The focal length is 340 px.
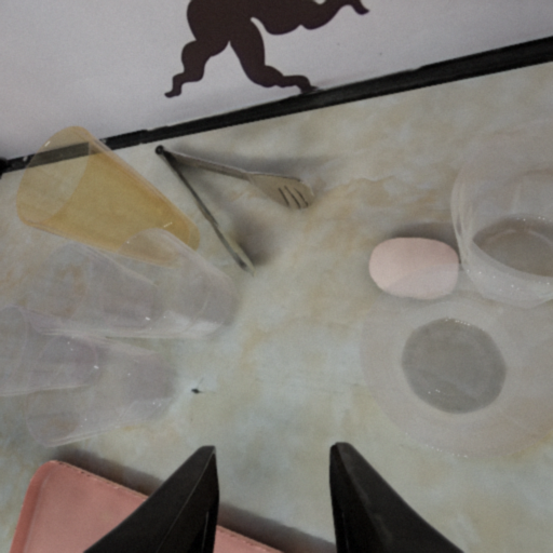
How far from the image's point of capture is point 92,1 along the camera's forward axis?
33.4 cm

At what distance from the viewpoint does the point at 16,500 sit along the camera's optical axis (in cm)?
36.3

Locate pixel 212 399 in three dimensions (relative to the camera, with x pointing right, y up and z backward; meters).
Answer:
(-0.057, -0.108, -0.297)

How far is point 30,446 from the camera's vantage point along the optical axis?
1.240 ft

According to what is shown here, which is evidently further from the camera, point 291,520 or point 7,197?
point 7,197

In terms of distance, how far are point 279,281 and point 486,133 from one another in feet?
0.664

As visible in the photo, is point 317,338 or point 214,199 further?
point 214,199

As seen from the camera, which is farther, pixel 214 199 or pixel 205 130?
pixel 205 130

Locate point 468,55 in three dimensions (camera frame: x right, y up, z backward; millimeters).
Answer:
(174, 200, -305)

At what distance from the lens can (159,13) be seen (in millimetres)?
334

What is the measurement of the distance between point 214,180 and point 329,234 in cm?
15.8

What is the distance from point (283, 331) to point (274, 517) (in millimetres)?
137

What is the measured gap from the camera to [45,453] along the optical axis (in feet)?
1.197

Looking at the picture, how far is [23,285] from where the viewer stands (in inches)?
18.87

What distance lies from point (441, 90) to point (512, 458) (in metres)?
0.283

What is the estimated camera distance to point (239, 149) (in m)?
0.373

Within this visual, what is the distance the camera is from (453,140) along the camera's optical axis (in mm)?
271
